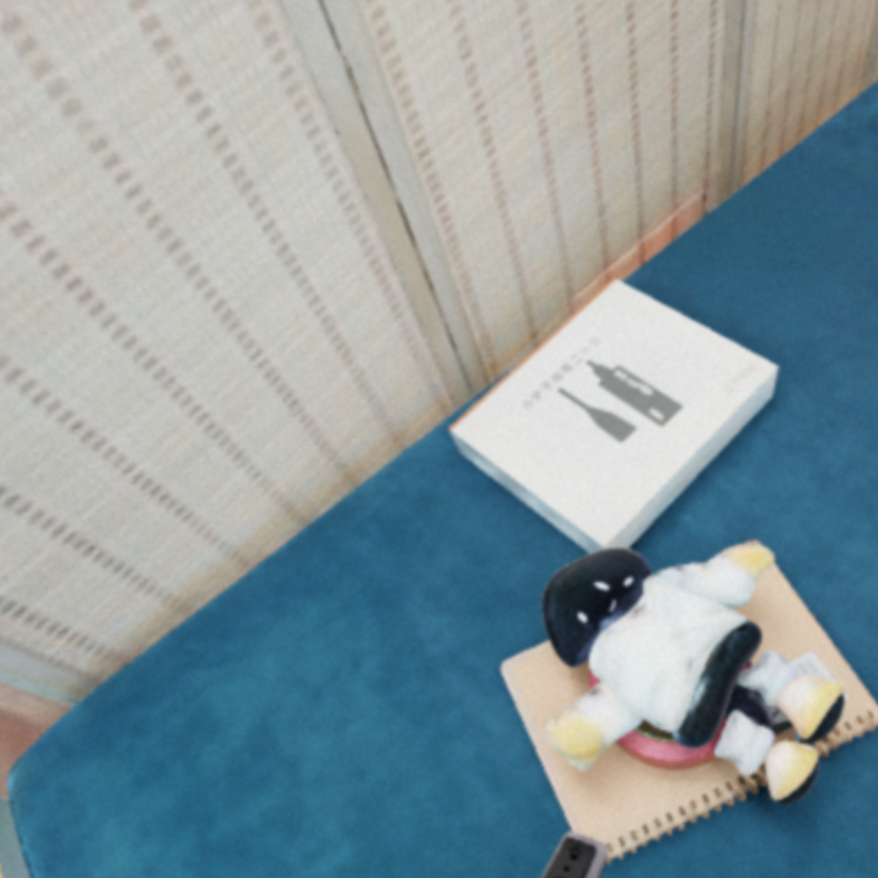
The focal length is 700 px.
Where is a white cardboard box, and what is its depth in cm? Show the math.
Location: (628, 355)
Endpoints: (524, 503), (696, 322)
Span in the image = sqrt((696 - 524)^2 + (503 - 322)^2) = 250 px
Real span ≈ 20.7 cm
Depth = focal length * real span / span in the image = 700 * 20.7 / 250 = 58.0 cm
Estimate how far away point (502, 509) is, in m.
0.577
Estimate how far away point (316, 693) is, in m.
0.535
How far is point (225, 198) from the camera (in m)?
0.466
